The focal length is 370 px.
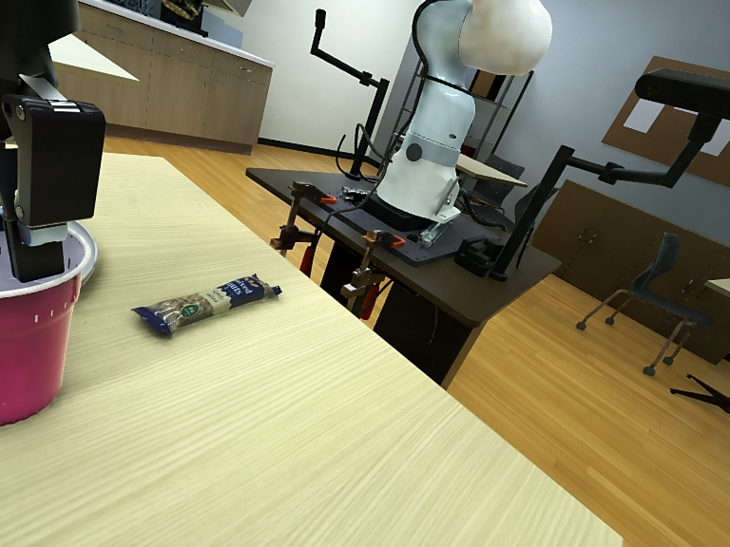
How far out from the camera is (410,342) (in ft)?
4.030

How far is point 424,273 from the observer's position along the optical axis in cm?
64.4

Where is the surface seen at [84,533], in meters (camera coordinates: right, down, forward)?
(-0.159, 0.147, 0.212)

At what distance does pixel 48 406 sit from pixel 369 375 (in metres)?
0.269

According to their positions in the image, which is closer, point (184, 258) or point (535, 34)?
point (184, 258)

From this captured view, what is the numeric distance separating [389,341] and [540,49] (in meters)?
0.923

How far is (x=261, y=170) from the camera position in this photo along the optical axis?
33.34 inches

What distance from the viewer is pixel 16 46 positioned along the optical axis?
152 millimetres

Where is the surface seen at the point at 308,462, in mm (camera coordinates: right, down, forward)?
(-45, 149, 296)

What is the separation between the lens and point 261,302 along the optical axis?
455 millimetres

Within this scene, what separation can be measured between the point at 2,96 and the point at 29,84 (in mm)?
16

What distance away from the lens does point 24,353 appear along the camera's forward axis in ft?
0.721

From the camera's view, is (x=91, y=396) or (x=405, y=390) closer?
(x=91, y=396)

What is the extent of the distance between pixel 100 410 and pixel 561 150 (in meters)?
0.717

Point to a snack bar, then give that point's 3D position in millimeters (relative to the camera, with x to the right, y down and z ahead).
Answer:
(225, 294), at (-154, 24, 414)

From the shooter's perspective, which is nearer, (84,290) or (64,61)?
(84,290)

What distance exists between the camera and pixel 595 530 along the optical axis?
334mm

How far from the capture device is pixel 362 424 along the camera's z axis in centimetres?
34.7
